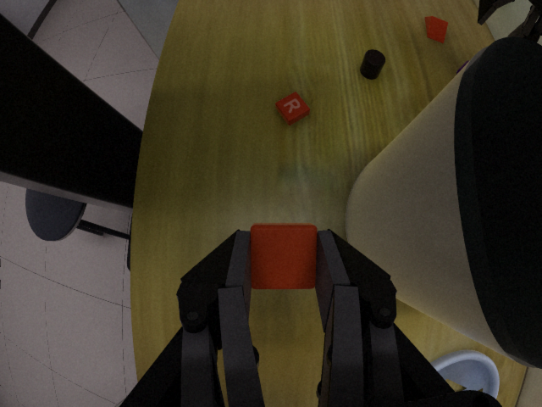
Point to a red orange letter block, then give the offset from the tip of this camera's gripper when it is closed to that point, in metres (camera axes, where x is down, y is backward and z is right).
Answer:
(288, 106), offset (-0.139, -0.176, 0.015)

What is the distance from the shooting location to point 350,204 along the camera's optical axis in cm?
27.8

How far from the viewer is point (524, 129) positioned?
15.4 cm

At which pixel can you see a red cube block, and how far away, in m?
[273,253], 0.120 m

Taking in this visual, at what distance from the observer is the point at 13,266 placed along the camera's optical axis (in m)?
1.113

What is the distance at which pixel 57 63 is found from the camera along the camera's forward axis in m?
0.217

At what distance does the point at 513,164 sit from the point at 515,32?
0.169 m

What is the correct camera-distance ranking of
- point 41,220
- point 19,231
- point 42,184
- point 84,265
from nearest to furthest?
point 42,184 → point 41,220 → point 84,265 → point 19,231

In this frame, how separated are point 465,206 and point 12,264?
6.814 ft

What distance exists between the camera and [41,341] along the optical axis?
1.029 m

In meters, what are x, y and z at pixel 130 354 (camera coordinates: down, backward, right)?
(0.706, -0.993, -0.658)

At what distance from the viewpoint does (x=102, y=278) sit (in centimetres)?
105.7

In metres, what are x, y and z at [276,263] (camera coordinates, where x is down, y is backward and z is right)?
(0.027, -0.120, 0.003)

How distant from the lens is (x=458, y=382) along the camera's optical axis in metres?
0.235

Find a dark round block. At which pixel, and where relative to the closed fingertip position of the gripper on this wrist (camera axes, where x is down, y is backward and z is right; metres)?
[373,69], offset (-0.193, -0.167, 0.123)

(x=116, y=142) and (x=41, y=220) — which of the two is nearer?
(x=116, y=142)

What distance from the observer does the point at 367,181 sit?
223 millimetres

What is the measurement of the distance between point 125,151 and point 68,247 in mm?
1111

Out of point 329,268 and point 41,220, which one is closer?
point 329,268

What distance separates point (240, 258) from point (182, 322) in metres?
0.036
